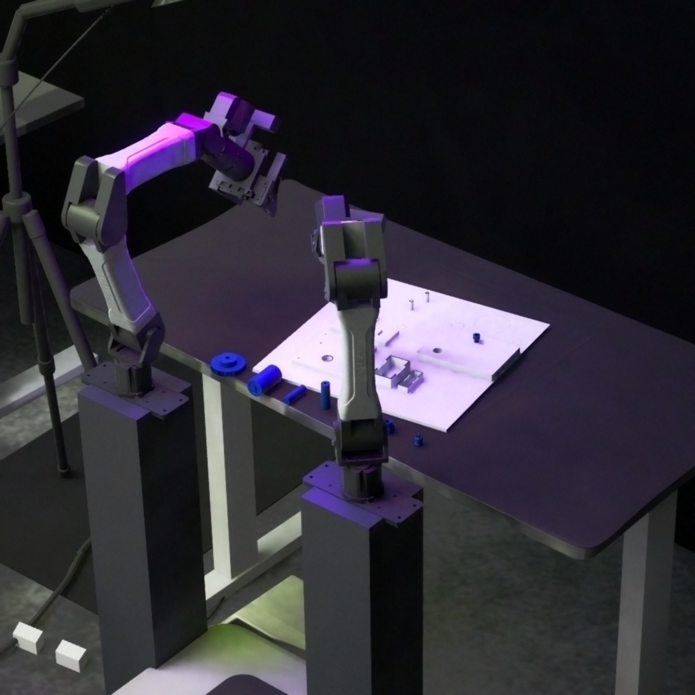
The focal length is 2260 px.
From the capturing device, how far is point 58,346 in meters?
5.472

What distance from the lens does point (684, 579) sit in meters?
4.659

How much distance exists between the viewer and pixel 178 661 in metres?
4.116

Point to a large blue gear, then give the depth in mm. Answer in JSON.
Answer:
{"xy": [231, 367], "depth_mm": 3923}

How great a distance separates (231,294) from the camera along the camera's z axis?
4.153 meters

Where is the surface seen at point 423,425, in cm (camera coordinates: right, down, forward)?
(12.6, 13.1, 377.8)

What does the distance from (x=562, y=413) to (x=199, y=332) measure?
685 millimetres

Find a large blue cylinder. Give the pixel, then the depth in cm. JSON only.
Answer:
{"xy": [258, 389], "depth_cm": 385.2}

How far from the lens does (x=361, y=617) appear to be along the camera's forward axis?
364.9 centimetres

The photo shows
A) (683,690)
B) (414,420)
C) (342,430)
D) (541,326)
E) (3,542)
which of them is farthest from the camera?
(3,542)

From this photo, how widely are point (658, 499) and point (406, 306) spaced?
696 mm

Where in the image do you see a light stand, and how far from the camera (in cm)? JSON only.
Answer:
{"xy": [30, 310], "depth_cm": 428.1}

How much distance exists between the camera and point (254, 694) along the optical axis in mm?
4025

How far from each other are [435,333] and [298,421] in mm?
334

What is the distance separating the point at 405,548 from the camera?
143.75 inches

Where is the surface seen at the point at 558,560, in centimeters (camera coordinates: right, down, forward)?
(44.1, 44.5, 471.9)

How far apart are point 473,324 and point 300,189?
62.2 cm

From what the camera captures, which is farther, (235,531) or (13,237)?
(235,531)

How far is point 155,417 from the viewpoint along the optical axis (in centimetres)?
385.0

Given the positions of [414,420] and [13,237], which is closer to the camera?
[414,420]
